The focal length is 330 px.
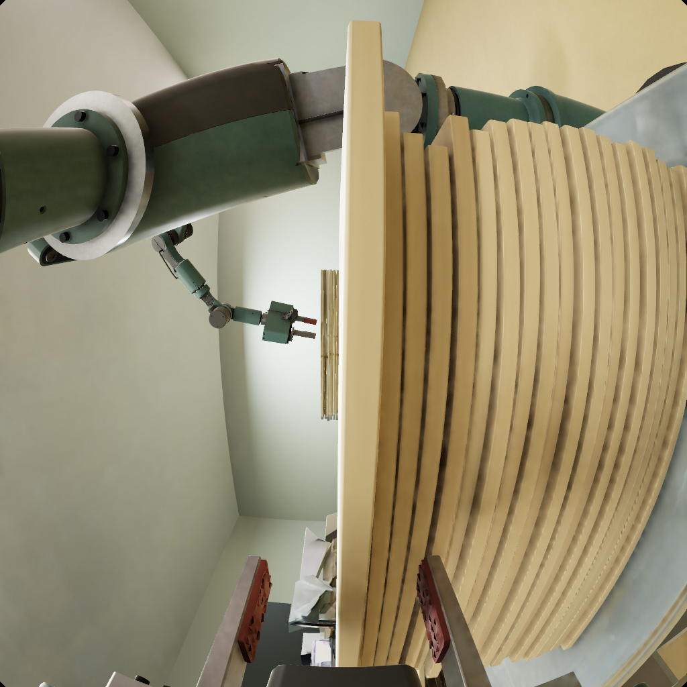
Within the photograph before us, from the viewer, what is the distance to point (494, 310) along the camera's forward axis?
0.128 metres

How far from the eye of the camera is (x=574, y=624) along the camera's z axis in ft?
0.491

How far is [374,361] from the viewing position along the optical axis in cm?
7.4

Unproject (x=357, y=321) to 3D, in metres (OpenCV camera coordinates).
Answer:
(0.003, -0.005, 0.072)

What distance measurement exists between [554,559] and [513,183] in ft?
0.661

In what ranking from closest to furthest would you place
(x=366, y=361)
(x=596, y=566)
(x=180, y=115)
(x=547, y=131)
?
1. (x=366, y=361)
2. (x=547, y=131)
3. (x=596, y=566)
4. (x=180, y=115)

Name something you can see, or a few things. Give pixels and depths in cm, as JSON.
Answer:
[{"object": "flat brown cardboard box", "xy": [354, 414], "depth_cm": 7.5}]

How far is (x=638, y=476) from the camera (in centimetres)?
12.6

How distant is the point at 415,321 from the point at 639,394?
126mm

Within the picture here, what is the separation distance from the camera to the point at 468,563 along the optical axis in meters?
0.141

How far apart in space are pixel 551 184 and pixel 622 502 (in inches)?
6.90

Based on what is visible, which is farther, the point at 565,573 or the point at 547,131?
the point at 565,573

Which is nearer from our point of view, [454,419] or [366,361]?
[366,361]

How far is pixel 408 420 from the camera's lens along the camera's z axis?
13.4 centimetres

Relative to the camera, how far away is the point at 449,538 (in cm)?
14.1

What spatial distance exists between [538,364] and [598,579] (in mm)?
181

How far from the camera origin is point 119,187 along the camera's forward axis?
8.41 inches

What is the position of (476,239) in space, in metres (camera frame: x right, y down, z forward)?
(0.054, -0.042, 0.122)
